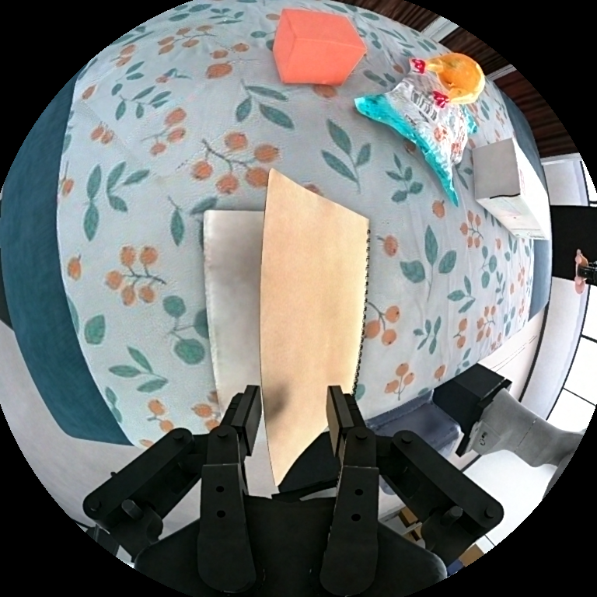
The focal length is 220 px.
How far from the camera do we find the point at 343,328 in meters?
0.17

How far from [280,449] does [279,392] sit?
0.163ft

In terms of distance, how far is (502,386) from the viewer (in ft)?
1.23

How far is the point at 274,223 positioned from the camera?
9.1 cm

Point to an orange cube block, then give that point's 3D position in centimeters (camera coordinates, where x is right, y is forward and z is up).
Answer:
(315,52), at (1.6, 10.6, 22.4)

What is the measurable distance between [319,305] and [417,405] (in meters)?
0.51

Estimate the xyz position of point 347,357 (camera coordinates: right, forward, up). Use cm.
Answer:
(4.4, 18.9, -5.4)

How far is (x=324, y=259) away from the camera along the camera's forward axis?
0.14 meters

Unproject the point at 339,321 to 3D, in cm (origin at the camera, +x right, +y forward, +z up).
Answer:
(3.2, 16.7, -1.8)

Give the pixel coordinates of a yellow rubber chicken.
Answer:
[441,97]

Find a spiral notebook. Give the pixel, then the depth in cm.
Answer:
(291, 256), 10.7 cm

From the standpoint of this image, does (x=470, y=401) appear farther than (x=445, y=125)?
Yes

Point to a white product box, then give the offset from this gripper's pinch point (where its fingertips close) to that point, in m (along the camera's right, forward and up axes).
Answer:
(512, 197), offset (0.290, 0.054, 0.196)

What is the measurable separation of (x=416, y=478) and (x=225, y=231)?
203mm

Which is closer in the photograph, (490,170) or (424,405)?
(490,170)

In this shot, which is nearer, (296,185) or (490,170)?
(296,185)

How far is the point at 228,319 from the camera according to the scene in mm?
184

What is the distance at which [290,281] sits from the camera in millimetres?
110

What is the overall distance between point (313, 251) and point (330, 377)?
0.351ft

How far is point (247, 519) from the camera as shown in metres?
0.04

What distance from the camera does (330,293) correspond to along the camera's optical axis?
0.15 m
